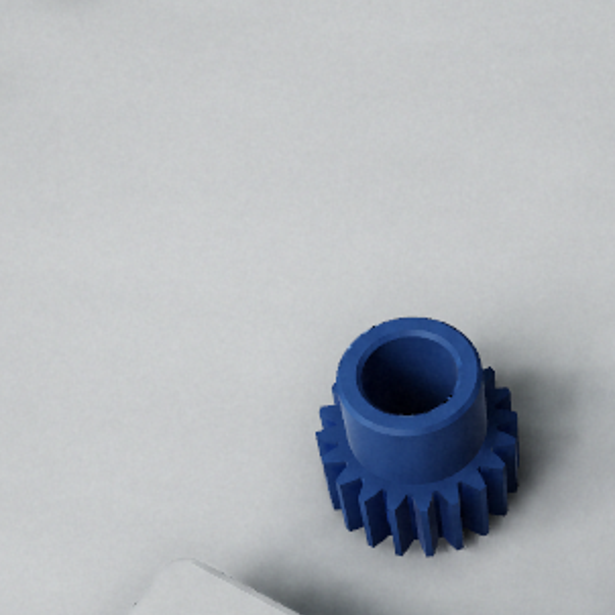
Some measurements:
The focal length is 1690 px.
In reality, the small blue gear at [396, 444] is 2.3 cm wide.
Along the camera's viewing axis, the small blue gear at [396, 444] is 17.8 cm out.
